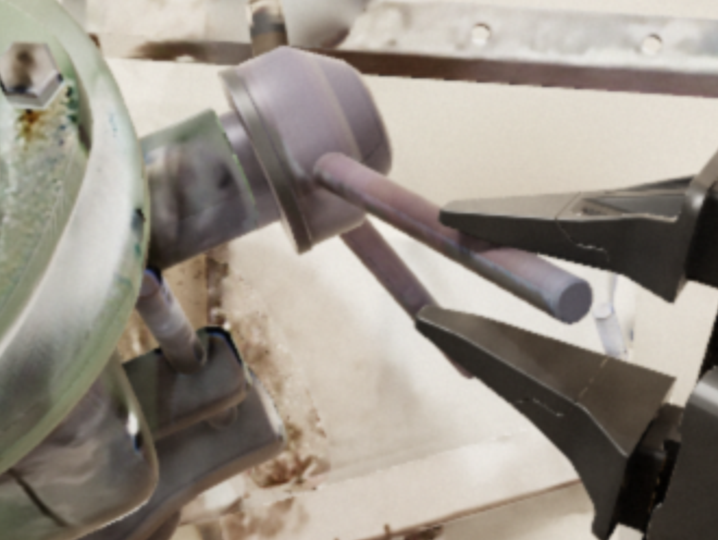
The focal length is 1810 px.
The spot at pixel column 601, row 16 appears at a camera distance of 105 cm.
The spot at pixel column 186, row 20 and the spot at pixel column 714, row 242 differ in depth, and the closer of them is the spot at pixel column 714, row 242.
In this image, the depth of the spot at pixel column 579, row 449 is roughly 48 cm.
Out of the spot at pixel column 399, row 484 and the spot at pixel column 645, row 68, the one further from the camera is the spot at pixel column 645, row 68.
